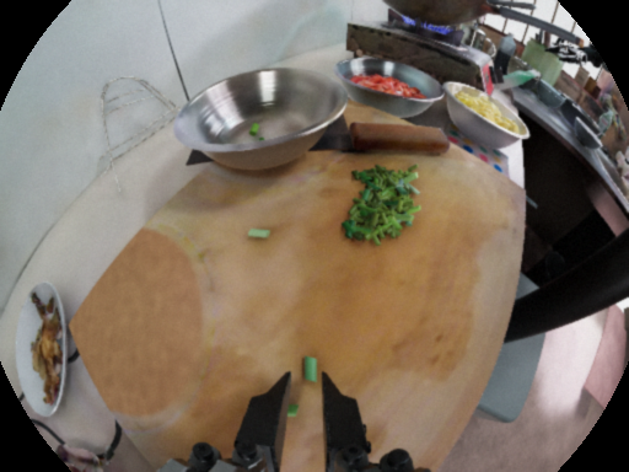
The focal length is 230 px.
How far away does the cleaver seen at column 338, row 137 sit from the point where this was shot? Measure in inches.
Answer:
9.2in
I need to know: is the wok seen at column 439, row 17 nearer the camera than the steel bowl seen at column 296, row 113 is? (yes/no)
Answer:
no
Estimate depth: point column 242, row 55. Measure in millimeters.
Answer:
378mm
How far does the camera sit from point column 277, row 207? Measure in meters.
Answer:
0.188m
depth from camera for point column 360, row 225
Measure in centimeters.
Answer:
17.5cm
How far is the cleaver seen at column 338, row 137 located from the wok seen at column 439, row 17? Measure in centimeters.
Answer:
43.2cm
